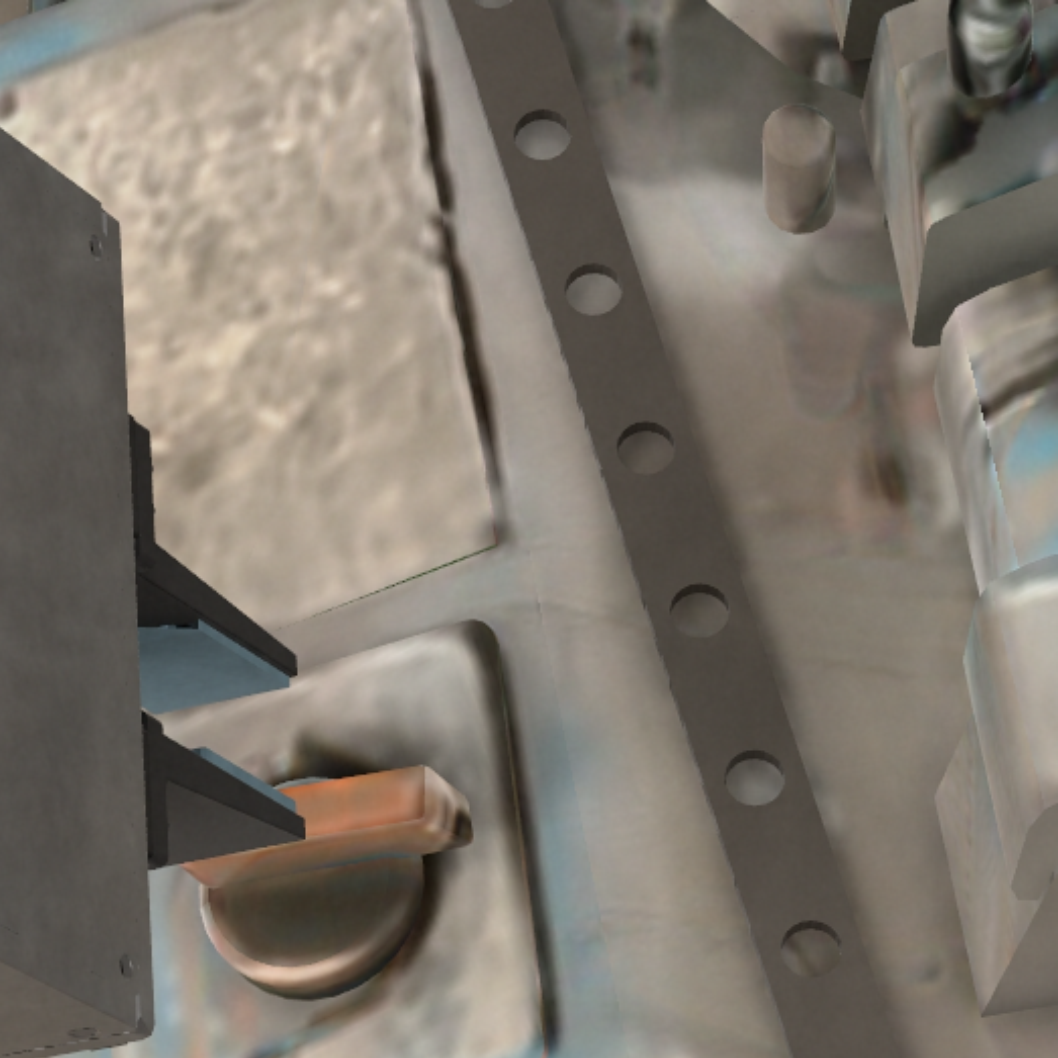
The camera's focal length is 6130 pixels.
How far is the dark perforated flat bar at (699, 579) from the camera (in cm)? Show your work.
Real size ~ 2.0 cm
Edge pixels: (641, 599), (738, 566)
Apparent size = sqrt((738 - 641)**2 + (599 - 566)**2) = 102 px
Distance from the camera = focal length * real size / apparent size = 6130 * 2.0 / 102 = 120.2 cm
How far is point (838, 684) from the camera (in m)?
1.165
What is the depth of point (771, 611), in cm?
117.2
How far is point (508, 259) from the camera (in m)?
1.207
